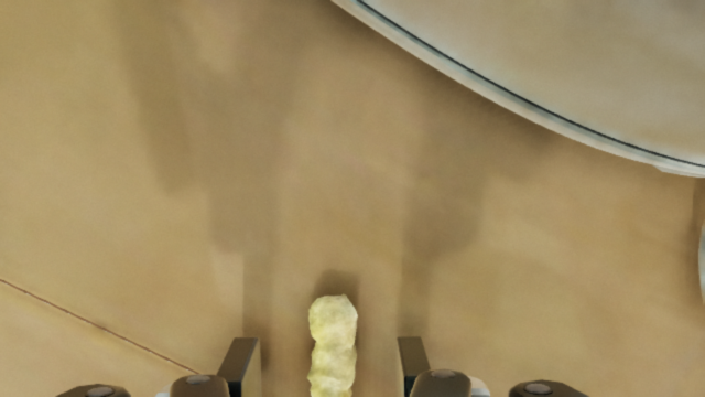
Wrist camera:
Along the approach direction, how far must the gripper still advance to reach the point at (589, 207)?
5 mm
TCP to the point at (704, 196), side/vertical/depth components?
right: 105 mm, up: 48 mm and forward: 5 mm
Tell the distance of the fingers tips to the point at (692, 385).
104 mm
